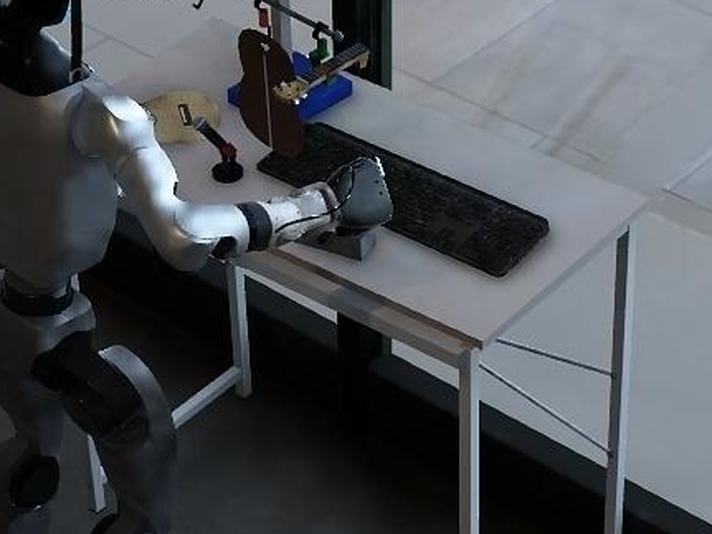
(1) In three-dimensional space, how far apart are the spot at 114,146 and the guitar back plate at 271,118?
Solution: About 1.6 feet.
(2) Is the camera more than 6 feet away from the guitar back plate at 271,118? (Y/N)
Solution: Y.
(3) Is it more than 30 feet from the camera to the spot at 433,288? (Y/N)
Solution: N.
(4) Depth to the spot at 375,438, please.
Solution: About 13.9 feet.
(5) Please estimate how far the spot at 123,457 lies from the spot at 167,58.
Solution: About 2.3 feet.
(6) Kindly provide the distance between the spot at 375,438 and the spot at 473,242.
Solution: About 2.9 feet.
